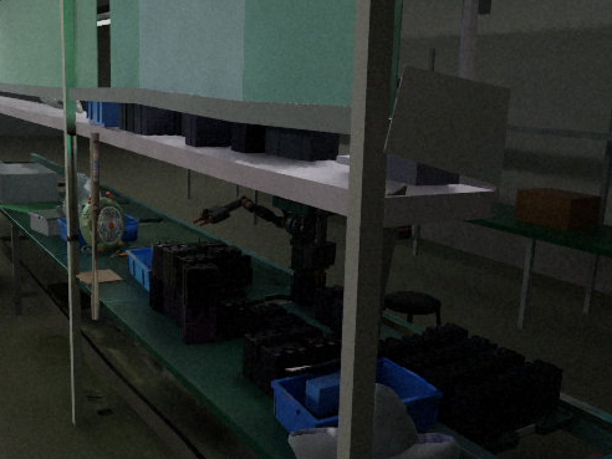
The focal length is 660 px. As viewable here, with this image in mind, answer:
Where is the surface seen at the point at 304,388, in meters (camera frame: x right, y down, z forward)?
(-0.005, 0.423, 1.746)

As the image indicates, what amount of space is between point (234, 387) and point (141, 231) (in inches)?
84.58

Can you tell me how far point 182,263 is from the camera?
227.9 centimetres

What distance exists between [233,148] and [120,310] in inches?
39.36

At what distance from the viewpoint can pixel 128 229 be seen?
3.550 meters

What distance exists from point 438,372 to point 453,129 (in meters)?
0.805

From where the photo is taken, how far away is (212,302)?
7.182 ft

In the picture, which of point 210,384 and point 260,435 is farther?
point 210,384

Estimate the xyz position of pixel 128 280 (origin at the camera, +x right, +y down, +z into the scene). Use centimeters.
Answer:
(-77.6, 22.3, 287.2)

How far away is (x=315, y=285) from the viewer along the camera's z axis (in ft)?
8.585

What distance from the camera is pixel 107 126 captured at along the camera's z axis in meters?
2.464

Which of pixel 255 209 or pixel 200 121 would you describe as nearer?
pixel 200 121

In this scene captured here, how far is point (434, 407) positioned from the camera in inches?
68.54

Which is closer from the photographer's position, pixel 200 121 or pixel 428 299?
pixel 200 121

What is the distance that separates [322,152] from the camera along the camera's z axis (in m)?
1.657

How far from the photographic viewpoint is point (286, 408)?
5.437 ft

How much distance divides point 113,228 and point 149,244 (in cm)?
28.5
